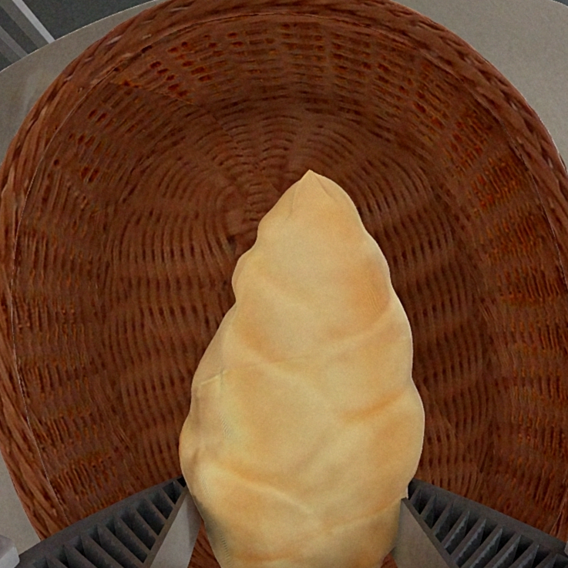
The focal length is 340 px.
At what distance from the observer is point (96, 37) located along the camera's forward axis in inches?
6.86

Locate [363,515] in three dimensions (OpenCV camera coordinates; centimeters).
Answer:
(2.6, 7.5, 9.2)

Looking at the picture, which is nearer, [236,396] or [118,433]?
[236,396]

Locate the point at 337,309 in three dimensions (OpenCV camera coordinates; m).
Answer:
(0.016, 0.007, 0.100)

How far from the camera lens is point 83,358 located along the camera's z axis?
0.14 m

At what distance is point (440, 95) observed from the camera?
12.6 cm

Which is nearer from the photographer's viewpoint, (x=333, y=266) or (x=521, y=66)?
(x=333, y=266)

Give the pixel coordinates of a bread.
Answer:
[267, 388]

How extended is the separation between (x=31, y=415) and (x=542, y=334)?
22.0cm

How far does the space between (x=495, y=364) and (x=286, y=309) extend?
124 millimetres

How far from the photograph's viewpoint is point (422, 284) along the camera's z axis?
15.6 cm

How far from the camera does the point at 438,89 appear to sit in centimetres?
12.4

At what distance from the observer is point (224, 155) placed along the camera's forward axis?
16.0 centimetres

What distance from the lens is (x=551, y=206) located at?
0.10 m

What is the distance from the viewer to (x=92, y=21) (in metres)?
1.03

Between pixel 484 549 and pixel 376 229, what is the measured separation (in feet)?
0.45

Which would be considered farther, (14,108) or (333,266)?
(14,108)

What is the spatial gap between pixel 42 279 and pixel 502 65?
0.993ft
